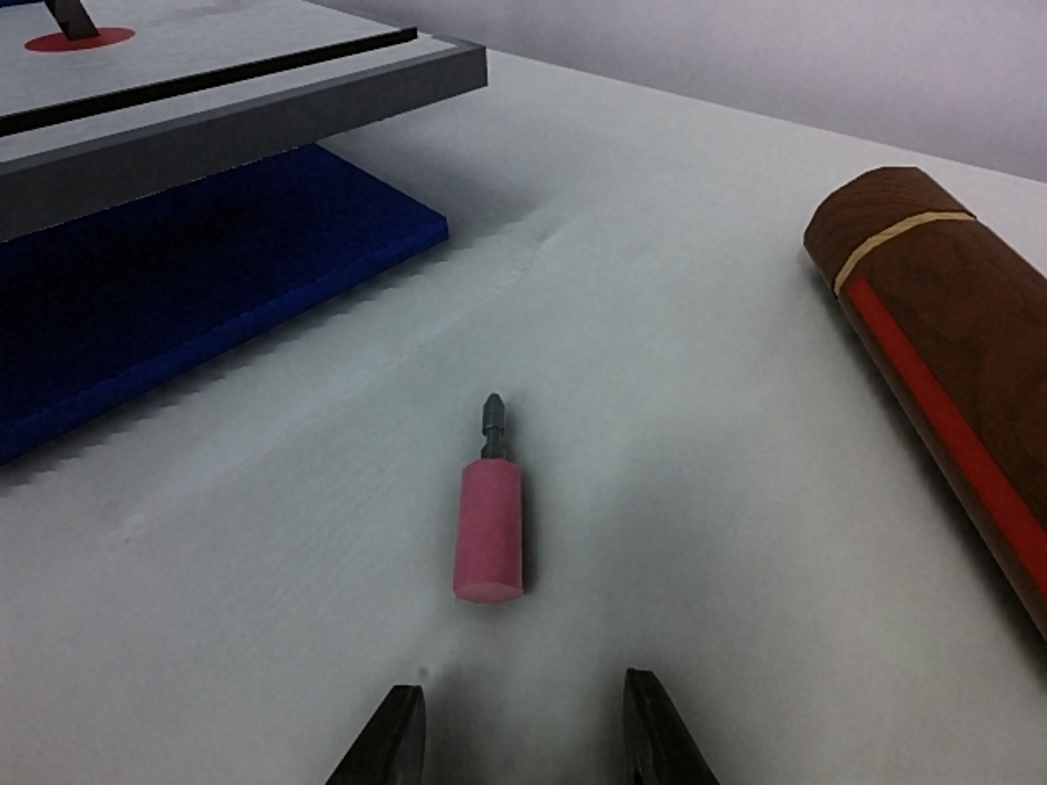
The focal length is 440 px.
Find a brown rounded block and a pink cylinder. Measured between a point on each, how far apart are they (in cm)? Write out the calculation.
Brown rounded block: pixel (900, 185), depth ≈ 15.7 cm
Pink cylinder: pixel (489, 565), depth ≈ 10.0 cm
Offset across the image ≈ 18.1 cm
Depth offset = 15.7 - 10.0 = 5.7 cm
Straight-line distance = √(offset across the image² + depth offset²) = √(18.1² + 5.7²) = 19.0 cm
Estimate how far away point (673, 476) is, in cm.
13.3
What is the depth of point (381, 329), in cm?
17.4
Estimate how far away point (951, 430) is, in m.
0.117
